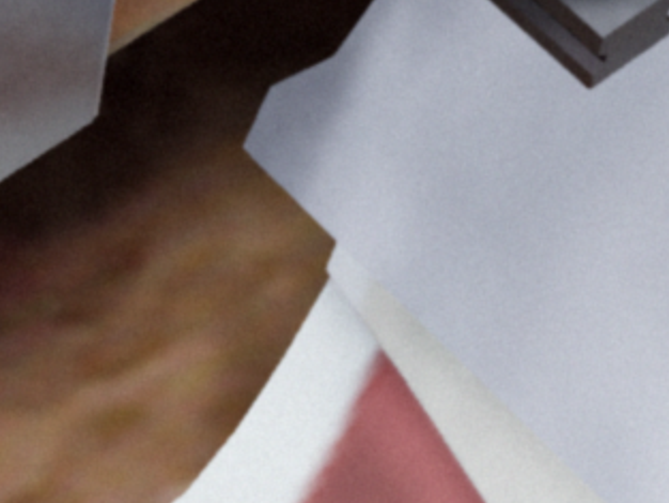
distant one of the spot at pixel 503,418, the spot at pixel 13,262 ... the spot at pixel 13,262
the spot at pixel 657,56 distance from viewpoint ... 0.328 m
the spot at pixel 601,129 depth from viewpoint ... 0.333 m
